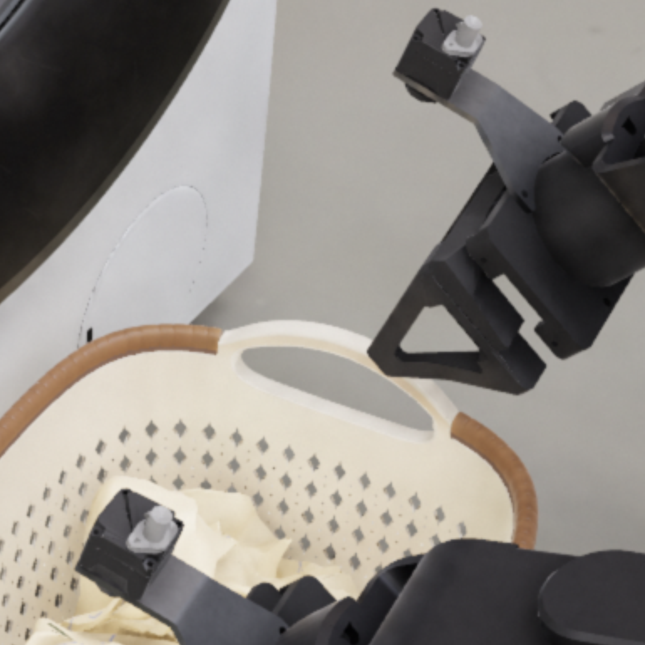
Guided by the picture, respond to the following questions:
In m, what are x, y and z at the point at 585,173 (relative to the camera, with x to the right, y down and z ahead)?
(0.104, -0.059, 1.265)

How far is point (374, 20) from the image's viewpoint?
187.5cm

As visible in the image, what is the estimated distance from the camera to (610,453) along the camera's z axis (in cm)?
161.3

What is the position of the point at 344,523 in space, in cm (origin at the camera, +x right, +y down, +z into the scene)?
(1.0, 9.1, 146.3)

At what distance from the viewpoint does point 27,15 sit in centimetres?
128.6

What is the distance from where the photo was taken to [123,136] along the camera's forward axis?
1.34m

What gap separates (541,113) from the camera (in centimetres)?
181.9

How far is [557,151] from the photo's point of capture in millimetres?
1304

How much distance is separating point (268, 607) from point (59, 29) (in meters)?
0.27

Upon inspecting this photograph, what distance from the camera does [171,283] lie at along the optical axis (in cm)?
157.1

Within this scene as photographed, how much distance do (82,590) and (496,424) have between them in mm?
276

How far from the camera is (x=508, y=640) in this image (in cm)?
101.3

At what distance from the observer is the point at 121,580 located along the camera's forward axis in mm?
1084

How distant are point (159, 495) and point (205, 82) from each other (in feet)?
0.69

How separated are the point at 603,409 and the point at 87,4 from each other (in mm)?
446

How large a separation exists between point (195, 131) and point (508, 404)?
234 mm

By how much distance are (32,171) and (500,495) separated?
0.25 meters

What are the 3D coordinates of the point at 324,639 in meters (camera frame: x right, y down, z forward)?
(0.001, 0.104, 1.062)
